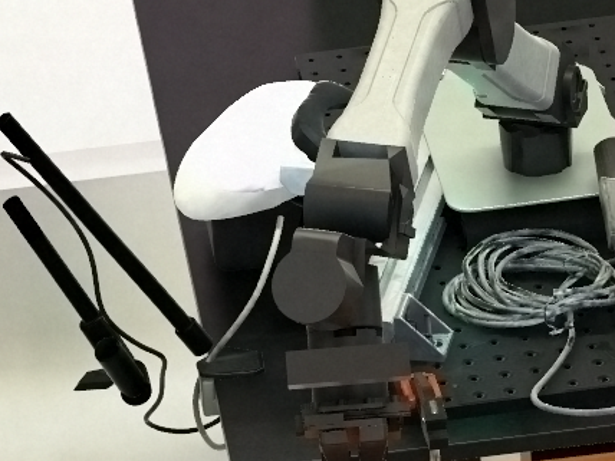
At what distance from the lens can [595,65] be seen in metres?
4.81

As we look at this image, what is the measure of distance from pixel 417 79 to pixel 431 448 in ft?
1.06

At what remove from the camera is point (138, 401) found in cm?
437.2

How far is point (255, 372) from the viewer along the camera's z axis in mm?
4425

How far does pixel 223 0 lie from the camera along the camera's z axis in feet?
16.36

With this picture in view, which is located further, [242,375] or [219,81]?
[219,81]

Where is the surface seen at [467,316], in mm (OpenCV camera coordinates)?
(131, 70, 4451)

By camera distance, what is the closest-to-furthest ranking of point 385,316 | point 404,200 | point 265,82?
1. point 404,200
2. point 385,316
3. point 265,82

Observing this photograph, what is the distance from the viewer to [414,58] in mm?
4141

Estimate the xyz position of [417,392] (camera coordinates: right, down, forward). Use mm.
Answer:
(88, 130, 4353)

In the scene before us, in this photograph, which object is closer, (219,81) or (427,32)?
(427,32)

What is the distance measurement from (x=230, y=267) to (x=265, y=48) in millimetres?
395

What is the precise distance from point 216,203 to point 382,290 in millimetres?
154

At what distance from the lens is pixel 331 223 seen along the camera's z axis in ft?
13.35

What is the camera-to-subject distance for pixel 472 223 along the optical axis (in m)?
4.55

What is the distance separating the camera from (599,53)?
4831 millimetres

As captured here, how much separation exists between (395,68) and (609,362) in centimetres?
38.6
